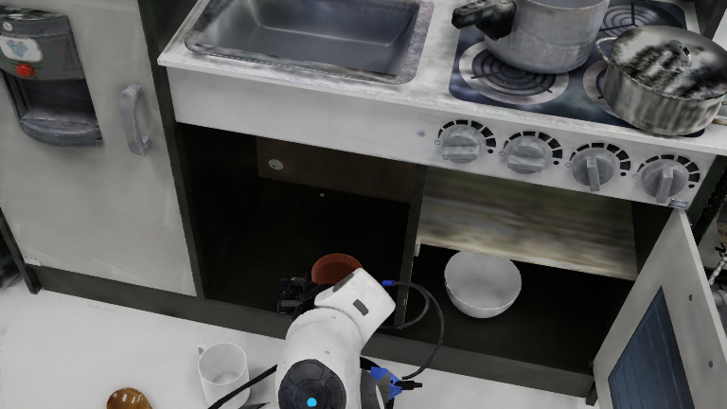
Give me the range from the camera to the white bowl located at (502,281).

The z-distance from the camera to the white bowl located at (502,281) is 113.6 cm.

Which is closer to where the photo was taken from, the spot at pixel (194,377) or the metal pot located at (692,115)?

Comparing the spot at pixel (194,377) with the metal pot located at (692,115), the nearer to the camera is the metal pot located at (692,115).

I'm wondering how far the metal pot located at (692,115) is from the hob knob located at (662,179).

The estimated distance from the metal pot located at (692,115) to the hob knob located at (662,179) is 7.7 cm.

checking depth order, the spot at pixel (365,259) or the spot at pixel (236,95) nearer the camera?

In the comparison between the spot at pixel (365,259) and the spot at pixel (236,95), the closer to the camera is the spot at pixel (236,95).

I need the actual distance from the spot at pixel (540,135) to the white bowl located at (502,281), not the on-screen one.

The distance separating the spot at pixel (540,135) and the white bowl located at (502,281) is roughly 41.6 cm.

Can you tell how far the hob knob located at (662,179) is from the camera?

As far as I can tell, the hob knob located at (662,179) is 75.1 cm from the camera.

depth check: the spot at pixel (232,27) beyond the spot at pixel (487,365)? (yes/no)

No.

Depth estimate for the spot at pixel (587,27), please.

In camera coordinates, the spot at pixel (587,27) has a depth of 74.7 cm.

